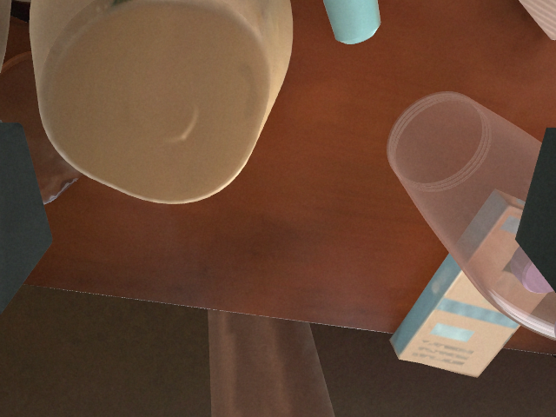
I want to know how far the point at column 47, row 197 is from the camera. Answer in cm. 33.5 centimeters
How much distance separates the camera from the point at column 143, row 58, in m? 0.135 meters
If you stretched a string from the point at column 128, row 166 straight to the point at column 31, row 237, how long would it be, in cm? 7.6 centimeters
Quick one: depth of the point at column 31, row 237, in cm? 7.7 centimeters
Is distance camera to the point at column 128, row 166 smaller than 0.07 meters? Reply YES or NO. NO
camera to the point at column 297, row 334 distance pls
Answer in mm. 768 millimeters
